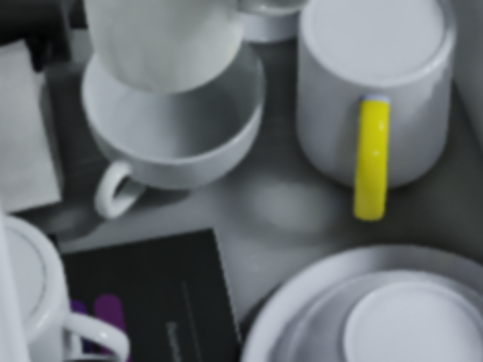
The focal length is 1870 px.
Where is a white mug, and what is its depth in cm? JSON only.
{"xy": [346, 87], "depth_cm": 94.0}
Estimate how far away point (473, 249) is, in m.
0.98
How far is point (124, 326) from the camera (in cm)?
95.7
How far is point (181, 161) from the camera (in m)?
0.96
